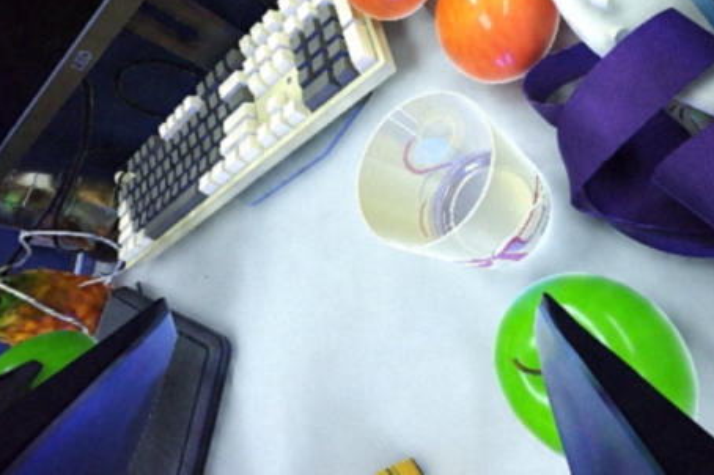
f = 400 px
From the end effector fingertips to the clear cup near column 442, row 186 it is 177mm.
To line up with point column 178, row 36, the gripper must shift left.
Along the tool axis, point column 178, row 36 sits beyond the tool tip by 375mm.
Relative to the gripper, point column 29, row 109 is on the left.
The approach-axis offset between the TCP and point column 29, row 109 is 252mm.
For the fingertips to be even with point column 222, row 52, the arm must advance 382mm.
